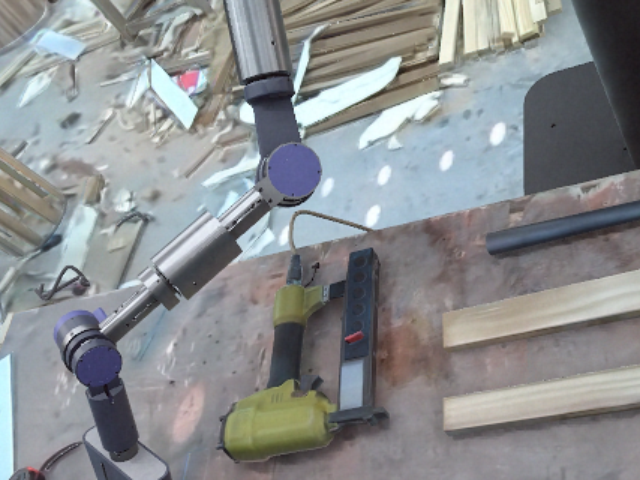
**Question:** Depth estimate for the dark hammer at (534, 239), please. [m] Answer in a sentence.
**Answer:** That's 1.12m.

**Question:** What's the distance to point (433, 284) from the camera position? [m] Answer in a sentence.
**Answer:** It's 1.19m away.

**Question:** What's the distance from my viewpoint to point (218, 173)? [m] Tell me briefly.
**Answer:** Looks like 2.77m.

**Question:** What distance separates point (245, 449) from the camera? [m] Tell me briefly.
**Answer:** Roughly 1.13m.

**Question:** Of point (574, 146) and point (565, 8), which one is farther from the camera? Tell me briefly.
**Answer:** Point (565, 8), I'd say.

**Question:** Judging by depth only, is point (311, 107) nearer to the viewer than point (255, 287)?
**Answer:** Nope.

